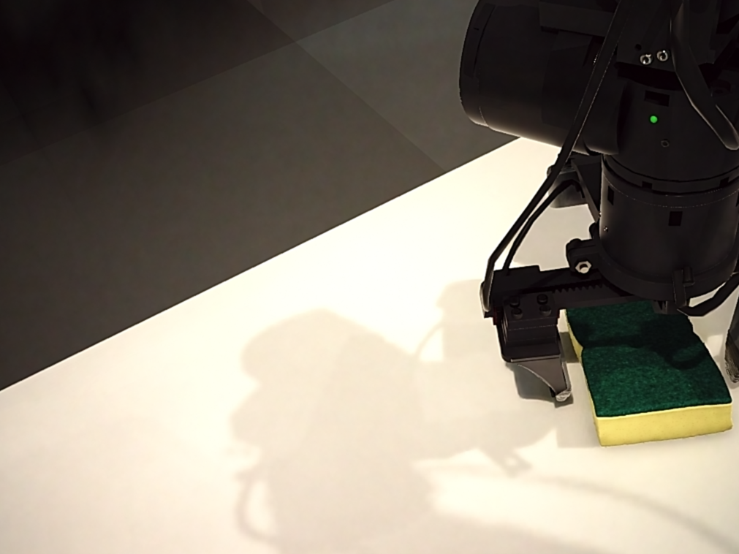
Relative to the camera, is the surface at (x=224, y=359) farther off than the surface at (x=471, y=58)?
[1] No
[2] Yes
[2] Yes
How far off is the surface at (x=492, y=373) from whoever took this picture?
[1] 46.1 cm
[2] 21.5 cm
[1] 46.1 cm
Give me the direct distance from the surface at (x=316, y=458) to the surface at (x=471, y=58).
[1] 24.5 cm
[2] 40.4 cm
[1] 24.5 cm
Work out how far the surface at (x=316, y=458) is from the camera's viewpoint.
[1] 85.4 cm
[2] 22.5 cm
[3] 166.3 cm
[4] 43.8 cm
[4] 43.8 cm
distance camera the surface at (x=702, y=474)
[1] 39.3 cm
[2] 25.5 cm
[1] 39.3 cm
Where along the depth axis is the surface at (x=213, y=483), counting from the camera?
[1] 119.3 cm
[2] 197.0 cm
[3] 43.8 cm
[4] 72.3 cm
[3] 43.8 cm
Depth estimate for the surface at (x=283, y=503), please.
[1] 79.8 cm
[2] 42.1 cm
[2] 42.1 cm
